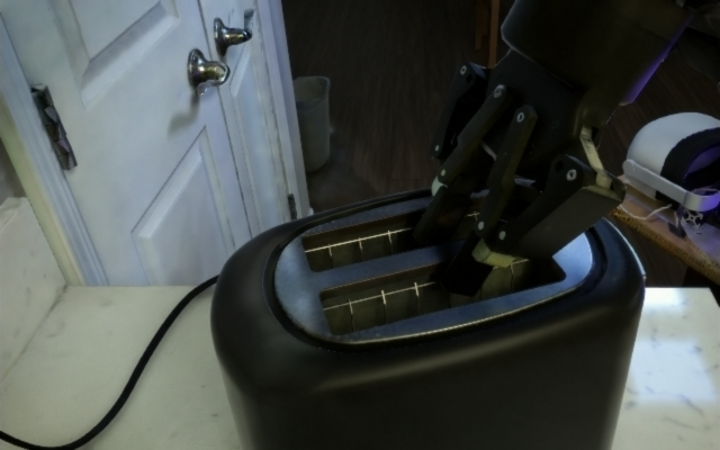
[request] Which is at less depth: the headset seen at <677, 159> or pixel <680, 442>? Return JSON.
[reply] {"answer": "pixel <680, 442>"}
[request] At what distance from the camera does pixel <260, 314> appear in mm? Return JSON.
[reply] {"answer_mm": 341}
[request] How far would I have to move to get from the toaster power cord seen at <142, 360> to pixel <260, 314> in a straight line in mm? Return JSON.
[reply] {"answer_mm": 278}
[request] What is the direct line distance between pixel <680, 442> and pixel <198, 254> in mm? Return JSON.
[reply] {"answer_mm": 789}
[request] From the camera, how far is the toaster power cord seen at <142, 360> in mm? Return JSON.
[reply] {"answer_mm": 570}
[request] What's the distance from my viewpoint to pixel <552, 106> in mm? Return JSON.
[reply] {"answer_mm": 303}
